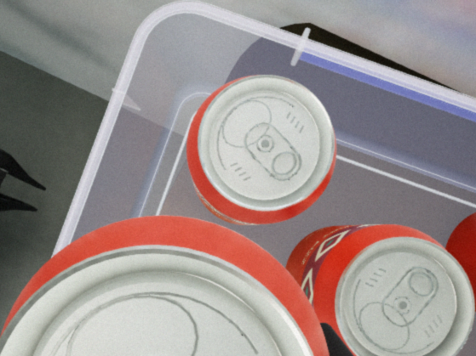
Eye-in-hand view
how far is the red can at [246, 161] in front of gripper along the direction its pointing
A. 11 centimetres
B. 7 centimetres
A
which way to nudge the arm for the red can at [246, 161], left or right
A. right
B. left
A
